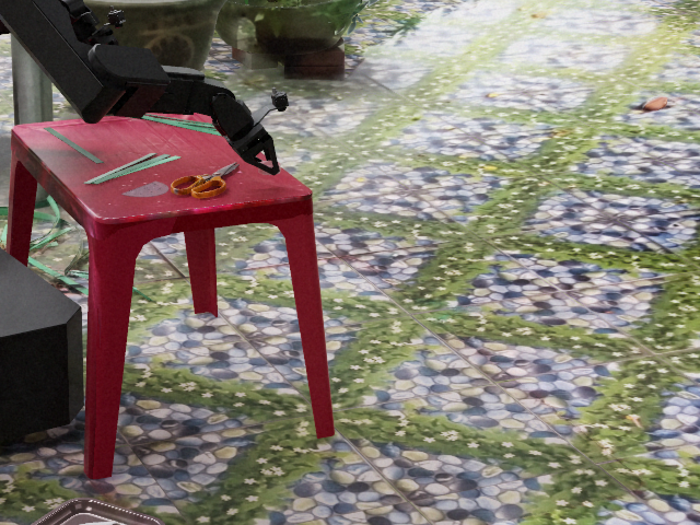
**Question:** Give the depth of pixel [126, 520] relative to the camera.
A. 46.4 ft
B. 22.2 ft
C. 10.6 ft
**Answer:** C

**Question:** What's the camera's distance to the purple half round protractor at [156, 187]?
A. 11.2 ft
B. 3.7 ft
C. 6.5 ft
**Answer:** A

**Question:** Give the depth of the light green strap at [39, 265] relative to the camera.
A. 7.1 ft
B. 14.3 ft
**Answer:** B

**Question:** In this picture, how far from the camera is the orange handled scissors at [217, 175]?
A. 11.4 ft
B. 5.3 ft
C. 2.5 ft
**Answer:** A

**Question:** Straight-line distance, the orange handled scissors at [217, 175] to pixel [126, 520]?
A. 1.2 ft
B. 2.2 ft
**Answer:** B

**Question:** From this vantage point, how far off is pixel [79, 363]?
A. 11.6 ft
B. 6.9 ft
C. 4.2 ft
**Answer:** A

**Question:** Distance from the light green strap at [39, 265] to the purple half round protractor at [156, 187]?
A. 3.3 ft
B. 26.9 ft
C. 13.4 ft
D. 6.7 ft
**Answer:** A

